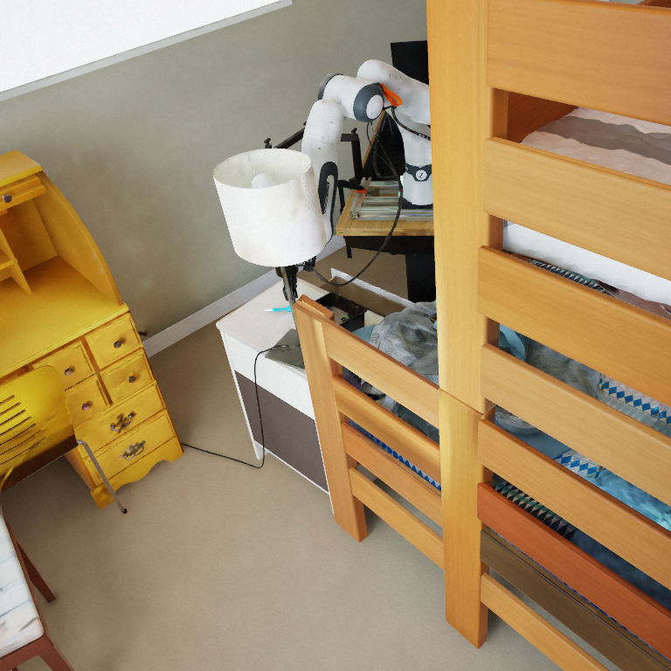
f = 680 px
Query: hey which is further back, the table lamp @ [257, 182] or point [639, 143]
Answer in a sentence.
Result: Between the table lamp @ [257, 182] and point [639, 143], the more distant from the lens is the table lamp @ [257, 182].
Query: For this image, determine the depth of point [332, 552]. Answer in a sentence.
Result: The camera sees point [332, 552] at a depth of 7.7 ft.
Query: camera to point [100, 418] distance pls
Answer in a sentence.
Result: As far as I can tell, point [100, 418] is 7.9 ft from the camera.
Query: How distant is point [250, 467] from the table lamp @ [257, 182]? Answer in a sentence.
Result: The actual distance between the table lamp @ [257, 182] and point [250, 467] is close to 4.3 ft.
